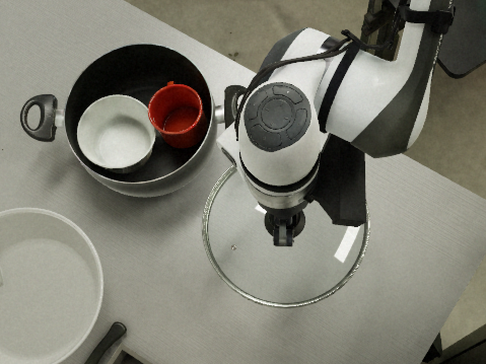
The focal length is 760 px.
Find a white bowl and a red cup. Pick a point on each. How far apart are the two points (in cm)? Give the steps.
White bowl: pixel (127, 124), depth ≈ 131.8 cm
Red cup: pixel (184, 116), depth ≈ 131.6 cm
Offset across the image ≈ 9.9 cm
Depth offset = 131.8 - 131.6 = 0.2 cm
Total distance = √(offset across the image² + depth offset²) = √(9.9² + 0.2²) = 9.9 cm
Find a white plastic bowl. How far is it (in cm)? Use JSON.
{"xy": [58, 321], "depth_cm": 125.0}
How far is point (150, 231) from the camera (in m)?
1.275
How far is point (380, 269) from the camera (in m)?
1.223
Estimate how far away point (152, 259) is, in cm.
126.3
